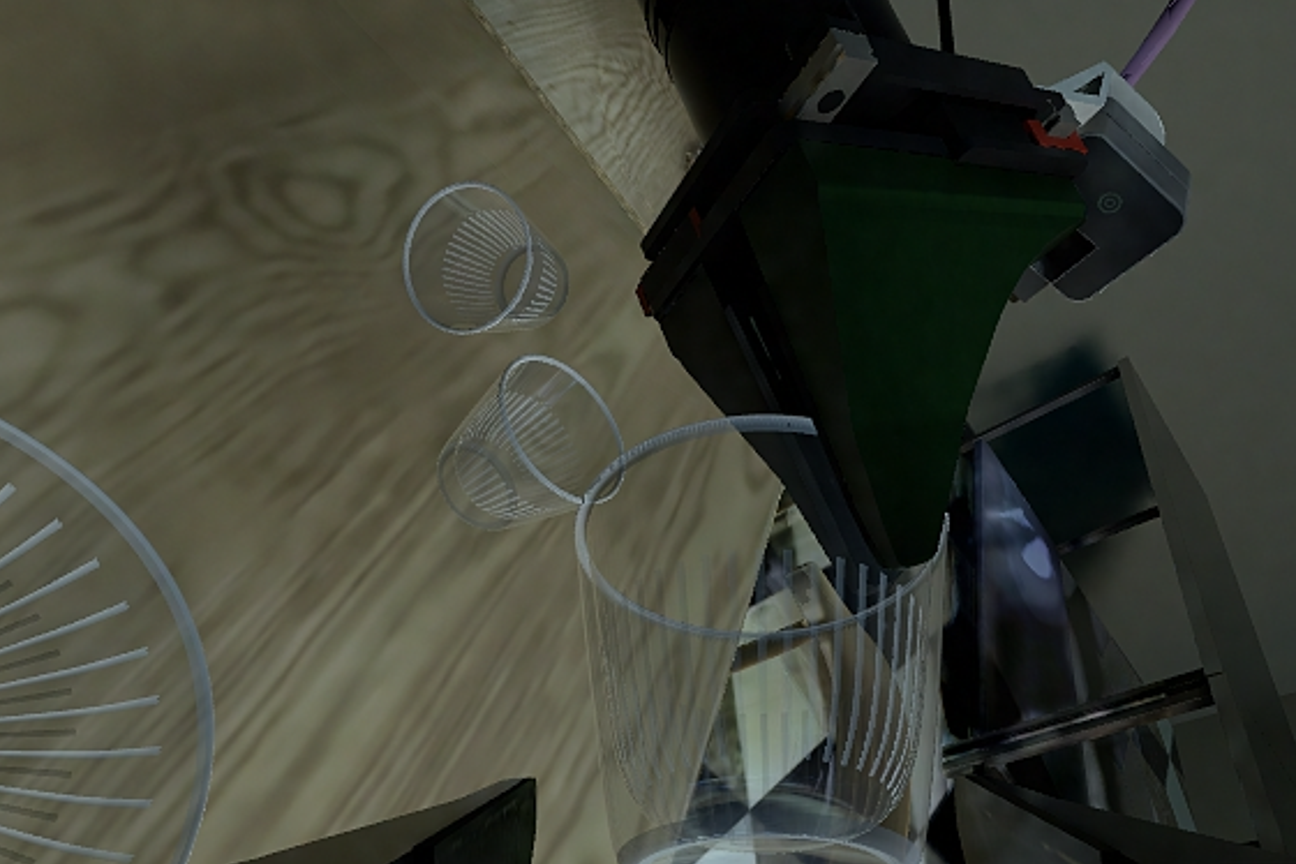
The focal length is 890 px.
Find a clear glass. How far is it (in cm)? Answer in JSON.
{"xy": [733, 620], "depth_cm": 15.9}
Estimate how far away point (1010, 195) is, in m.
0.202
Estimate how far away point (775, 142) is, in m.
0.169
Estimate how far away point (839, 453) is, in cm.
17.1
